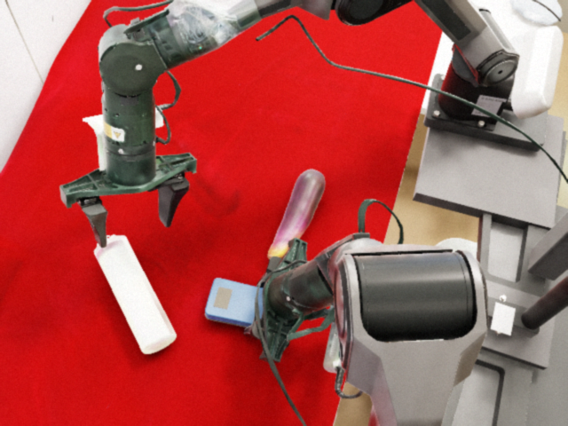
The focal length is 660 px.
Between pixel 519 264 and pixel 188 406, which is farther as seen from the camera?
pixel 519 264

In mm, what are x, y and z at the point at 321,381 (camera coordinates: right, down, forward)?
(50, 223, 870)

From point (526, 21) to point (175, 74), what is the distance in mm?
1071

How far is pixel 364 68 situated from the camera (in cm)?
111.3

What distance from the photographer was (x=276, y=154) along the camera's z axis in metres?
1.026

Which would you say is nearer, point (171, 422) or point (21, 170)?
point (171, 422)

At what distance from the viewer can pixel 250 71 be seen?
1.098 m

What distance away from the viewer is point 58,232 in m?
0.947

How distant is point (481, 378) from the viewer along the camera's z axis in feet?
2.813

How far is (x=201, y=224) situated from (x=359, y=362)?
56.1 centimetres

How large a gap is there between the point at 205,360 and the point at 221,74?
481 millimetres

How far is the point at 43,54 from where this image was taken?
1.065m

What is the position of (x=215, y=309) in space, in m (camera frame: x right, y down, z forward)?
(-0.092, 0.129, 0.878)

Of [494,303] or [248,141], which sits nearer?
[494,303]

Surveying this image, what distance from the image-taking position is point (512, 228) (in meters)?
0.960

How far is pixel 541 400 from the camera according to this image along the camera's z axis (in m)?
0.844

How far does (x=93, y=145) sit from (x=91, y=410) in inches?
15.88
